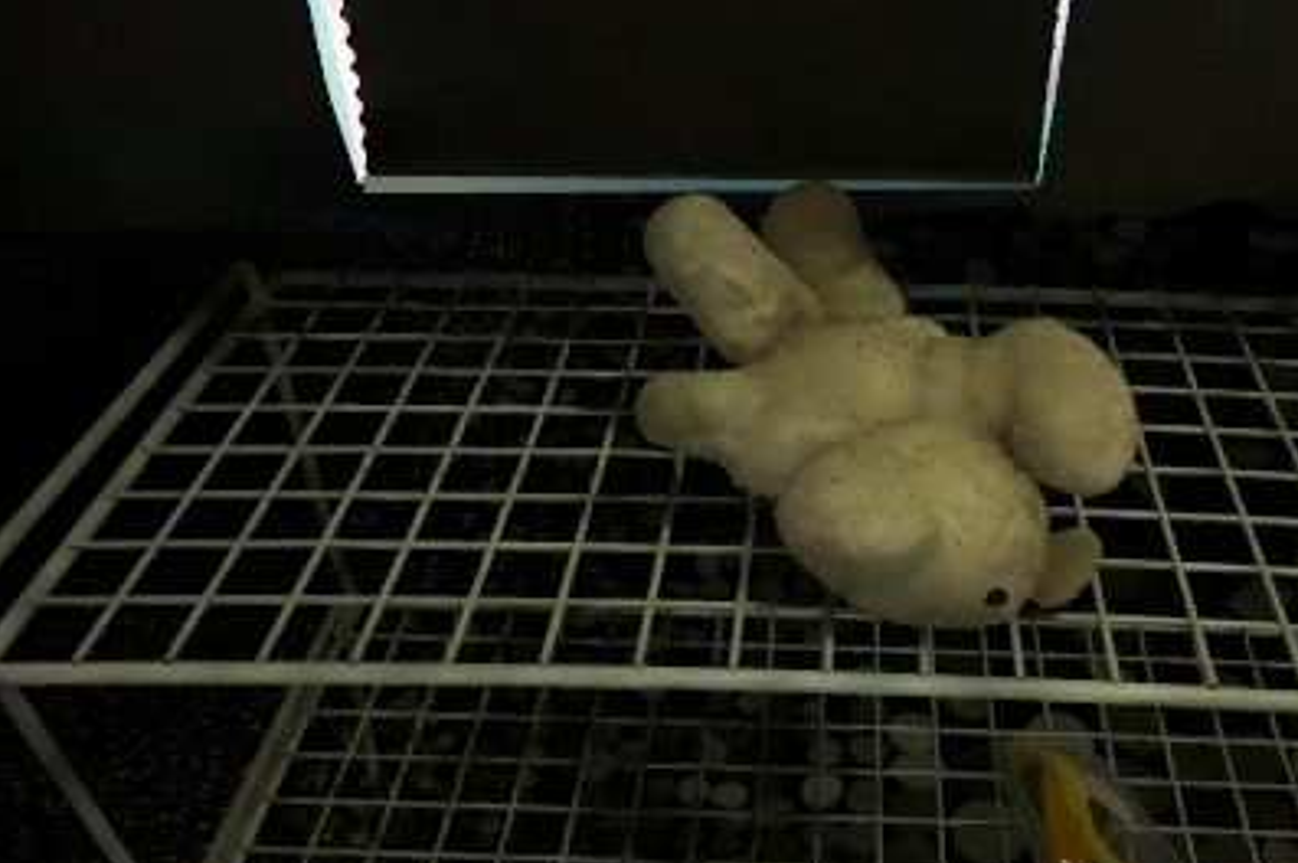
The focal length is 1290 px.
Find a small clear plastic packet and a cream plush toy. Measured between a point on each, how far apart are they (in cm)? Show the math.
Small clear plastic packet: at (1087, 835), depth ≈ 47.5 cm
Cream plush toy: at (877, 462), depth ≈ 35.7 cm
Gap in the image plane ≈ 15.2 cm
Depth gap = 47.5 − 35.7 = 11.8 cm
Straight-line distance = √(gap in the image plane² + depth gap²) = √(15.2² + 11.8²) = 19.2 cm
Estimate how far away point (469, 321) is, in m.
1.167
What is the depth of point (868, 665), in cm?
82.7
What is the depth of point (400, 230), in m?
1.322
